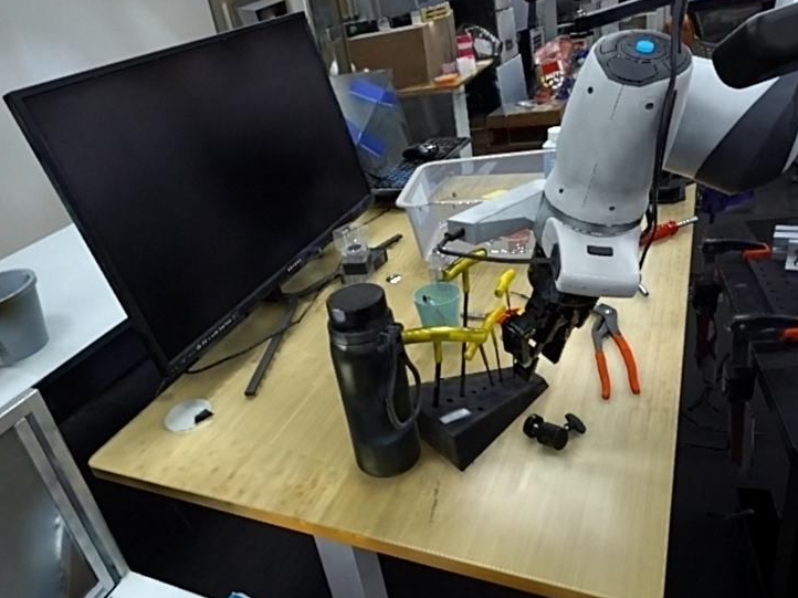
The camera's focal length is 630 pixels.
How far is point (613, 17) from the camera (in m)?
1.20
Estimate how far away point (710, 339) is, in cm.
118.1
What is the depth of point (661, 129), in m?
0.45
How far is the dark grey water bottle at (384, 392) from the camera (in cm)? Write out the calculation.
True size ≈ 9.4 cm
Endpoints: (342, 403), (420, 384)
Size in the image = √((420 - 342)² + (403 - 384)²) = 80 px
Distance from the camera = focal length × true size / size in the image = 630 × 9.4 / 80 = 74.0 cm
